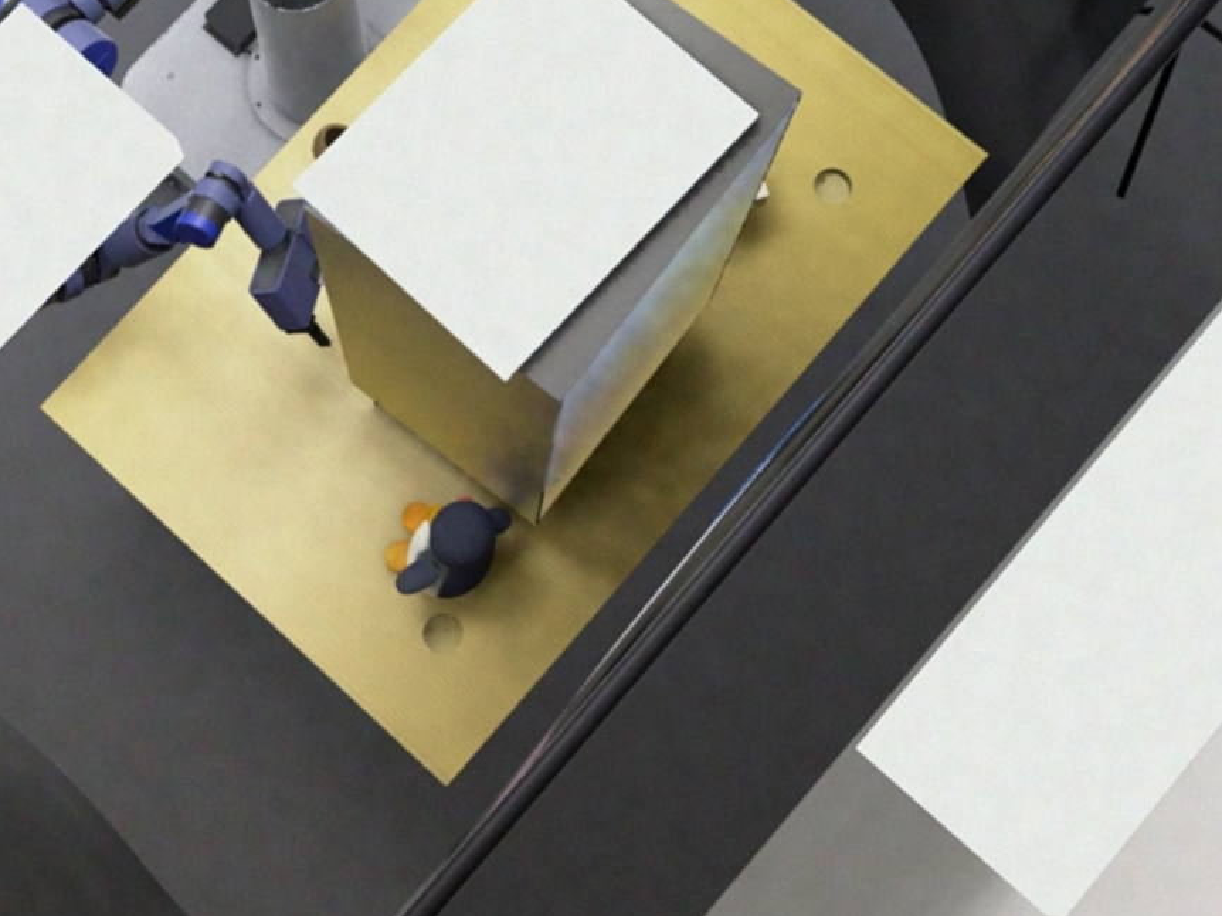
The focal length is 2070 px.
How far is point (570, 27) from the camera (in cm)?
206.8
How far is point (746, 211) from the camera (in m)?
2.40
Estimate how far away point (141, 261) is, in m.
2.67
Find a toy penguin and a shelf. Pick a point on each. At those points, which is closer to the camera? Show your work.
Toy penguin: at (469, 528), depth ~ 267.8 cm
Shelf: at (535, 204), depth ~ 202.1 cm
Compare the depths: 202.1 < 267.8
Closer to the camera: shelf
